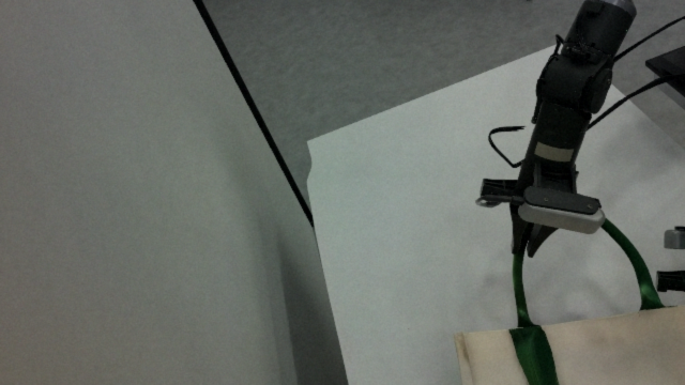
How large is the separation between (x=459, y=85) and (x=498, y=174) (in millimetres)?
293

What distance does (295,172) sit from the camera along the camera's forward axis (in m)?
2.363

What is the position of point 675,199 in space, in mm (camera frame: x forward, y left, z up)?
(871, -515, -11)

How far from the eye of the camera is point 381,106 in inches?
98.40

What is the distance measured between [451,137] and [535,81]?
0.219m

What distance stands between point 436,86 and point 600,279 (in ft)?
5.802

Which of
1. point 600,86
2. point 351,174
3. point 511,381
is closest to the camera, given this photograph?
point 600,86

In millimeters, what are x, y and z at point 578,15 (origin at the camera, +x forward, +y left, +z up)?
(623, -261, 196)

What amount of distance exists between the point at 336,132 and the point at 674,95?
25.37 inches

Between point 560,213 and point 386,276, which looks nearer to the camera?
point 560,213

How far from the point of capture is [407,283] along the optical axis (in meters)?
0.912

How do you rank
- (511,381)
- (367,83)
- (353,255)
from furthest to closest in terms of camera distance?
(367,83) > (353,255) > (511,381)

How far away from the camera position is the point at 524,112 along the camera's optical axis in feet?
3.622

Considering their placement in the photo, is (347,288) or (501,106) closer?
(347,288)

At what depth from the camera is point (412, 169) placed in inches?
42.89

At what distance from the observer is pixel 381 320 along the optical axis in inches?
34.65

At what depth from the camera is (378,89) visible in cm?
259.5

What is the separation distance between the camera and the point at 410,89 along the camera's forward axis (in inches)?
99.29

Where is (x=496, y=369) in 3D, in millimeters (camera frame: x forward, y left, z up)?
(652, -178, -205)

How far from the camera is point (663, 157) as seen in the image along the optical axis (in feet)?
3.057

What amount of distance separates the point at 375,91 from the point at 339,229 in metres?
1.649

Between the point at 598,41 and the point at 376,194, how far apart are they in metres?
0.542

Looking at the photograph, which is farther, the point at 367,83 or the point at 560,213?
the point at 367,83
